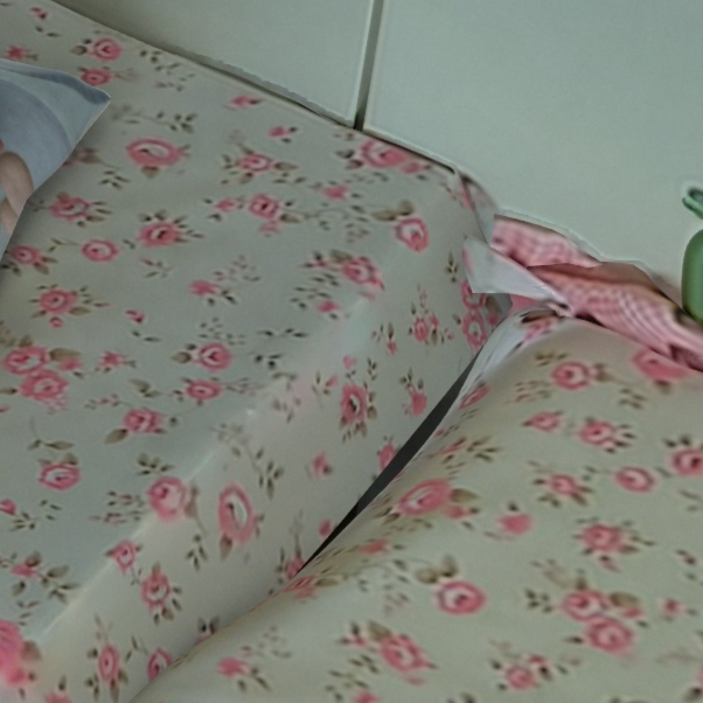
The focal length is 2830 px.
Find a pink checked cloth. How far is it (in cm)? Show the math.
Position in the image: (565, 272)
Edges: (586, 320), (612, 261)
Span in the image = sqrt((612 - 586)^2 + (320 - 261)^2) = 64 px
True span: about 3.3 cm
Distance = focal length * true span / span in the image = 2830 * 3.3 / 64 = 145.9 cm
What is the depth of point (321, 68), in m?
1.50
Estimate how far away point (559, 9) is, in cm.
139.4
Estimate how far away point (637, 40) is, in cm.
137.8
